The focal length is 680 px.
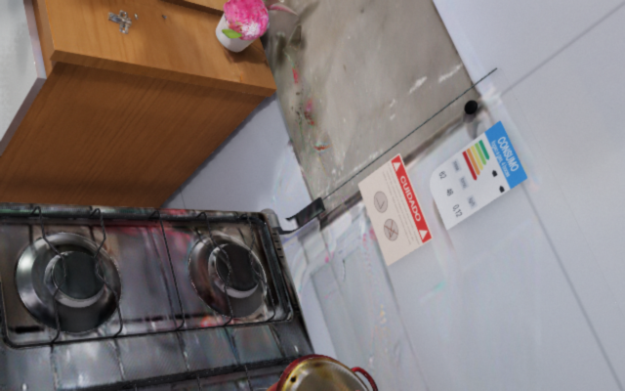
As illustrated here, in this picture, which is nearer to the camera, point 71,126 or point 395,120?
point 395,120

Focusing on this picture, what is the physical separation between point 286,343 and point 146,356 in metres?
0.238

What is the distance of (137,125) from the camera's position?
125.0 centimetres

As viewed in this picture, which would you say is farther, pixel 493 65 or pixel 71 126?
pixel 71 126

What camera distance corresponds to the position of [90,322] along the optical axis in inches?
34.44

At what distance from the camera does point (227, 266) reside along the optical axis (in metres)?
1.028

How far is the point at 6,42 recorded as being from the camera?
1156 millimetres

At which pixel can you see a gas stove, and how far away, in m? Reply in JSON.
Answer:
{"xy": [271, 345], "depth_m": 1.028}

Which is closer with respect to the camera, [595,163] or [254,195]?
[595,163]

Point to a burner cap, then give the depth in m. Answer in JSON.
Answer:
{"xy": [242, 266], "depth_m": 1.047}

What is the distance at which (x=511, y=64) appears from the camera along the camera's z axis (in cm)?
92.8

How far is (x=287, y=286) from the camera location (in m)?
1.108

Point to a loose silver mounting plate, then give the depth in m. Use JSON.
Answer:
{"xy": [114, 18], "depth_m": 1.091}

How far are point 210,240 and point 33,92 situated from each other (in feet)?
1.205

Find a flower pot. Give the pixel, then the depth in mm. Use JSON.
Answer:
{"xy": [256, 22], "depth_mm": 1160}

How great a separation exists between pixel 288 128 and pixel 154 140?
0.264 meters

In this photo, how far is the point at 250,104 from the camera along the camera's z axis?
4.283ft

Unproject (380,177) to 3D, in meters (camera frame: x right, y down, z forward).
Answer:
(0.107, -0.029, 1.067)

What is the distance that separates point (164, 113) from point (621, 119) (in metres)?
0.777

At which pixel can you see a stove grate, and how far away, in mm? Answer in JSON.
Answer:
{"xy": [58, 327], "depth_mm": 810}

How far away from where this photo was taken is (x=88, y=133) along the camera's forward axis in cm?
122.4

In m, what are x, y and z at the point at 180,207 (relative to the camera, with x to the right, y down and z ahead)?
(-0.304, 0.028, 1.554)
